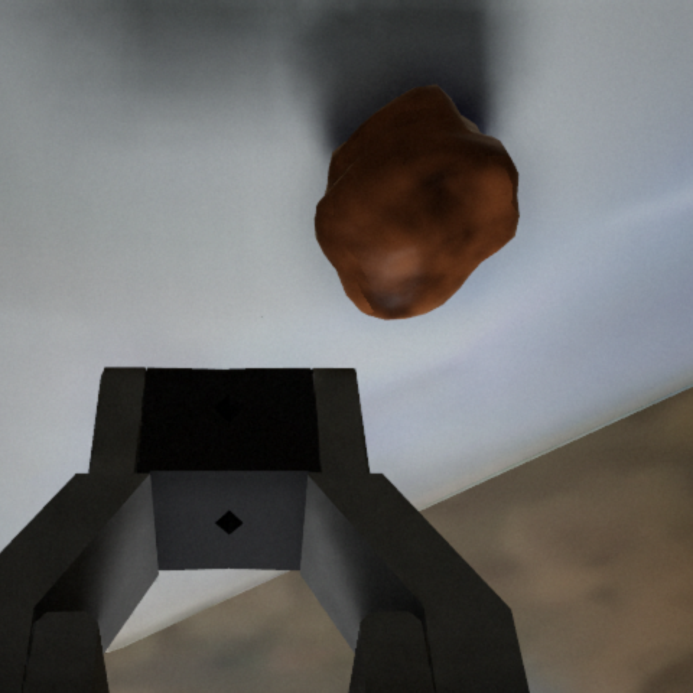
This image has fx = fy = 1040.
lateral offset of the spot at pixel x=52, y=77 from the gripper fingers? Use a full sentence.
The TCP must translate sideways to align with the spot at pixel x=52, y=77, by 2.2cm to the left.
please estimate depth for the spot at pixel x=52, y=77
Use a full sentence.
The scene depth at the spot at pixel x=52, y=77 is 13.1cm.
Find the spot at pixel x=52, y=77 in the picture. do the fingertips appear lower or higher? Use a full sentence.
The fingertips are lower in the picture.
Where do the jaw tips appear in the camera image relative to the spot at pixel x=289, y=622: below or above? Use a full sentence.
The jaw tips appear above the spot at pixel x=289, y=622 in the camera image.
